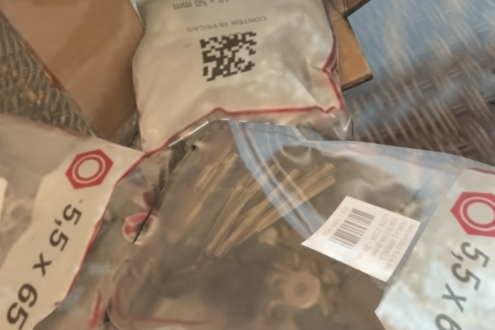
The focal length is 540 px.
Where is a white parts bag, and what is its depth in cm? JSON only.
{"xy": [192, 48], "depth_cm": 33.3}
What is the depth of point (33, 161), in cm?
32.3
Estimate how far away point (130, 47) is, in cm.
35.7
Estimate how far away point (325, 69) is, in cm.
34.5
